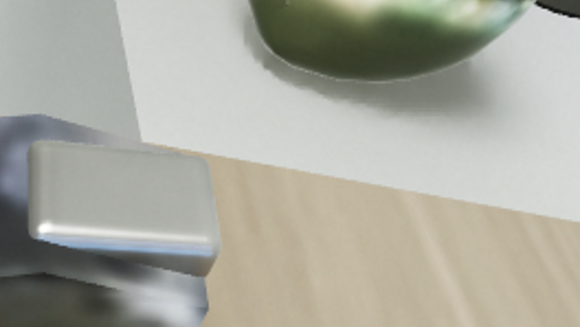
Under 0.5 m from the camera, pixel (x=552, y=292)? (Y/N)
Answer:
Y.
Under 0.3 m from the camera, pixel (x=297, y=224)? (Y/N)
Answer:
Y.
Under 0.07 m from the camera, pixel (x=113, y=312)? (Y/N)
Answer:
N.
